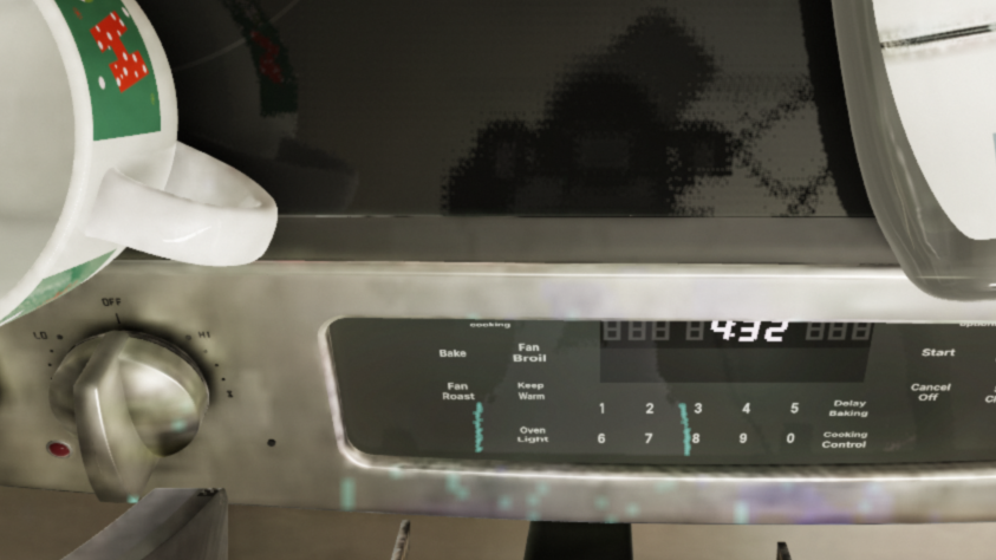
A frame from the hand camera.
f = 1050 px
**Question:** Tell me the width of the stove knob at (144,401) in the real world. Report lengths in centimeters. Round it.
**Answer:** 5

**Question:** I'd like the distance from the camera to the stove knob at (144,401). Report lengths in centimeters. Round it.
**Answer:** 36

